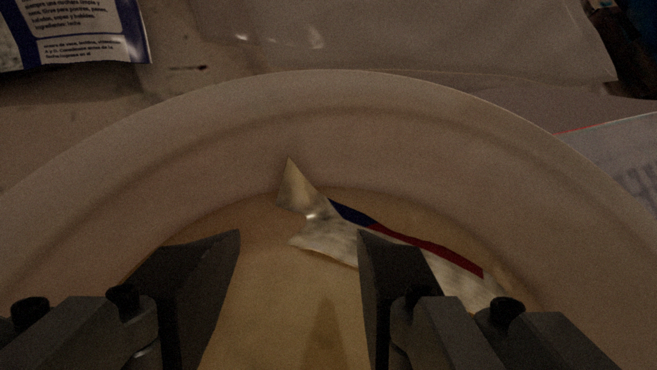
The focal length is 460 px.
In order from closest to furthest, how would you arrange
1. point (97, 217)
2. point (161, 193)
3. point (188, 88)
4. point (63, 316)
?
1. point (63, 316)
2. point (97, 217)
3. point (161, 193)
4. point (188, 88)

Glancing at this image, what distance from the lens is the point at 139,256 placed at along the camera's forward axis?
0.15 metres

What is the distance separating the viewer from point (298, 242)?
165mm

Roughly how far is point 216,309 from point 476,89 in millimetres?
294

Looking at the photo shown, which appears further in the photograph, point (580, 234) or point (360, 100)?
point (580, 234)

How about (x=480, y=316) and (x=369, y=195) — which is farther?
(x=369, y=195)

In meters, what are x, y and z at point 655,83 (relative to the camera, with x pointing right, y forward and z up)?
(0.272, 0.383, 0.084)

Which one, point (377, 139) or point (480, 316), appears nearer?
point (480, 316)

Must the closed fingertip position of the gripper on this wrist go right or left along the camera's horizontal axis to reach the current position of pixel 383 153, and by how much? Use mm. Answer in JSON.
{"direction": "right", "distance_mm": 30}

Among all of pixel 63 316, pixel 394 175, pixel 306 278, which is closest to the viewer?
pixel 63 316

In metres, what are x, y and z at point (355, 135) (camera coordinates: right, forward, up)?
(0.009, 0.160, 0.017)

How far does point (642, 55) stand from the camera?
382 mm

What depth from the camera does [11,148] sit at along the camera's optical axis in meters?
0.23

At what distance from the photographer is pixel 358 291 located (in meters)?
0.16

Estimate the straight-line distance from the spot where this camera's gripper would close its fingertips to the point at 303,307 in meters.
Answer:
0.02

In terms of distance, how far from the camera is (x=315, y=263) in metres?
0.16

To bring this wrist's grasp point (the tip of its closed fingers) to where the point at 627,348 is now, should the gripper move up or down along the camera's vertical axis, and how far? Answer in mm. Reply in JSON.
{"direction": "down", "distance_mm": 48}

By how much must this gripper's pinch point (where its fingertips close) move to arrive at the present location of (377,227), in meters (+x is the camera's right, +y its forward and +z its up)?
(0.029, 0.041, -0.001)

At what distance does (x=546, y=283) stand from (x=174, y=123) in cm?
16.6

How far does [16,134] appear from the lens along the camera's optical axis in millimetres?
234

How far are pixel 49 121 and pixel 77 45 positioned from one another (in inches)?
1.66

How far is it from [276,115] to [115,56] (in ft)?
0.51

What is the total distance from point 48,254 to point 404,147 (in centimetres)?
11.6

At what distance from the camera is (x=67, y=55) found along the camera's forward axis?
0.779 ft

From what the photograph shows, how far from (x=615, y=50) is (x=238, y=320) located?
425 mm

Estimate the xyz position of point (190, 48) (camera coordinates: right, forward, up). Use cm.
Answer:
(-8.6, 28.6, 8.5)

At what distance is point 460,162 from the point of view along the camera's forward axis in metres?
0.17
